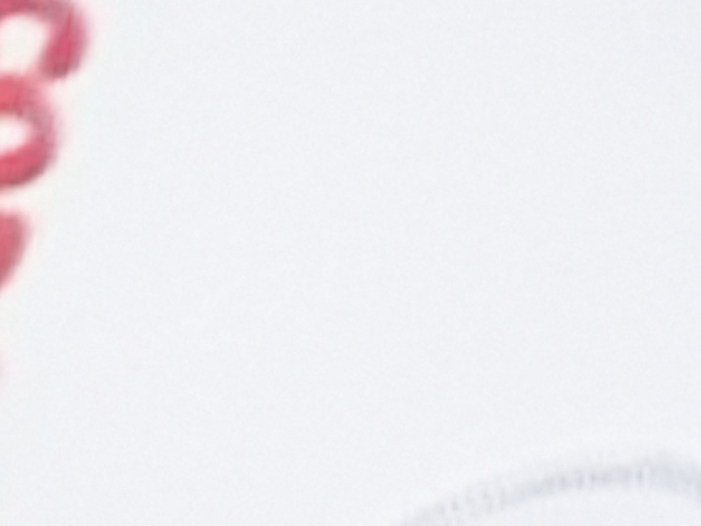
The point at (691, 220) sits 19.7 centimeters from the camera.
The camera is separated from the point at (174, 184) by 20.1 centimeters.
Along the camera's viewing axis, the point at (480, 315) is 19.5 centimeters out.
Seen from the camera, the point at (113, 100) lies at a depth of 20.5 centimeters.
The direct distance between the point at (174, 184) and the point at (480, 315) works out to 3.7 centimeters.
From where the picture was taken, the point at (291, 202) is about 20.0 centimeters away.
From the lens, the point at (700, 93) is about 20.2 centimeters away.
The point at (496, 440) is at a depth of 19.0 centimeters.
